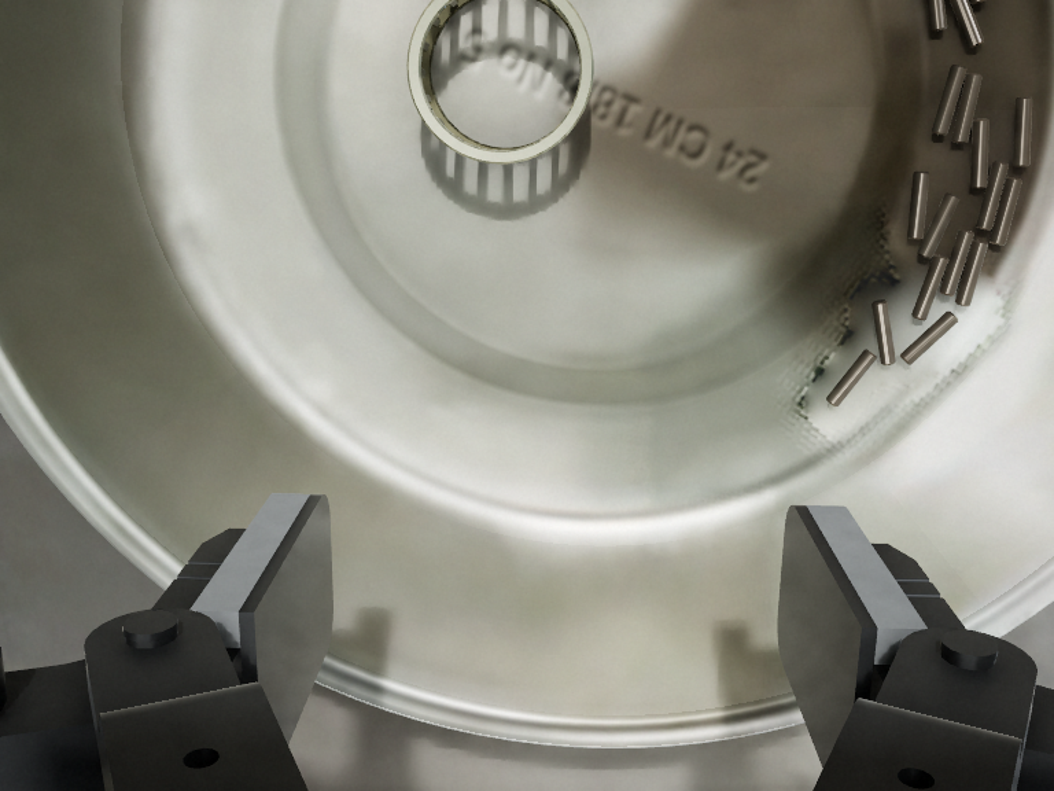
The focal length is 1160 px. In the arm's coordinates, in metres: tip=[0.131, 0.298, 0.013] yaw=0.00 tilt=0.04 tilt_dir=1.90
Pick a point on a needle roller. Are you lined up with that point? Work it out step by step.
Needle roller: pixel (994, 191)
Spot straight below the gripper: (562, 401)
Offset right in the image ≈ 0.083 m
Offset up in the image ≈ 0.045 m
Image right, in the arm's axes = (cos(yaw), sin(yaw)) = (cos(0.00), sin(0.00)) = (1.000, 0.000)
Image up, in the arm's axes = (-sin(yaw), cos(yaw)) = (0.000, 1.000)
Move = offset right * image right + offset up * image up = 0.083 * (1.000, 0.000) + 0.045 * (0.000, 1.000) = (0.083, 0.045) m
New position = tip + move = (0.131, 0.298) + (0.083, 0.045) = (0.214, 0.343) m
Length of the move = sqrt(0.083^2 + 0.045^2) = 0.094 m
Lined up (within 0.02 m)? 0.094 >= 0.02, so no
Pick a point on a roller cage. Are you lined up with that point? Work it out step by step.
Roller cage: pixel (420, 52)
Spot straight below the gripper: (562, 401)
Offset right in the image ≈ -0.027 m
Offset up in the image ≈ 0.069 m
Image right, in the arm's axes = (cos(yaw), sin(yaw)) = (cos(0.00), sin(0.00)) = (1.000, 0.000)
Image up, in the arm's axes = (-sin(yaw), cos(yaw)) = (0.000, 1.000)
Move = offset right * image right + offset up * image up = -0.027 * (1.000, 0.000) + 0.069 * (0.000, 1.000) = (-0.027, 0.069) m
New position = tip + move = (0.131, 0.298) + (-0.027, 0.069) = (0.104, 0.367) m
Length of the move = sqrt((-0.027)^2 + 0.069^2) = 0.074 m
Lined up (within 0.02 m)? 0.074 >= 0.02, so no
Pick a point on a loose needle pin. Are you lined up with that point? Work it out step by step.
Loose needle pin: pixel (851, 378)
Spot straight below the gripper: (562, 401)
Offset right in the image ≈ 0.058 m
Offset up in the image ≈ 0.007 m
Image right, in the arm's axes = (cos(yaw), sin(yaw)) = (cos(0.00), sin(0.00)) = (1.000, 0.000)
Image up, in the arm's axes = (-sin(yaw), cos(yaw)) = (0.000, 1.000)
Move = offset right * image right + offset up * image up = 0.058 * (1.000, 0.000) + 0.007 * (0.000, 1.000) = (0.058, 0.007) m
New position = tip + move = (0.131, 0.298) + (0.058, 0.007) = (0.189, 0.305) m
Length of the move = sqrt(0.058^2 + 0.007^2) = 0.058 m
Lined up (within 0.02 m)? 0.058 >= 0.02, so no
